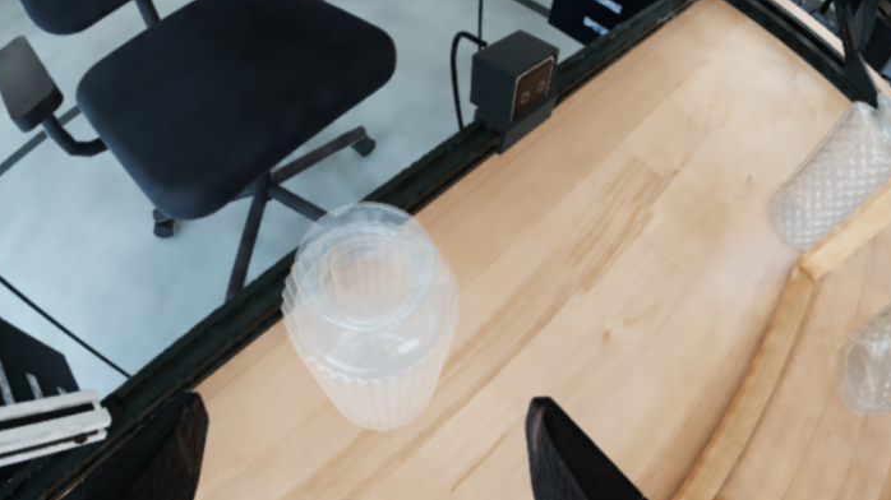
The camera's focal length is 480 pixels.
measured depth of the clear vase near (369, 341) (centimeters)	13
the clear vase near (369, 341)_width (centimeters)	5
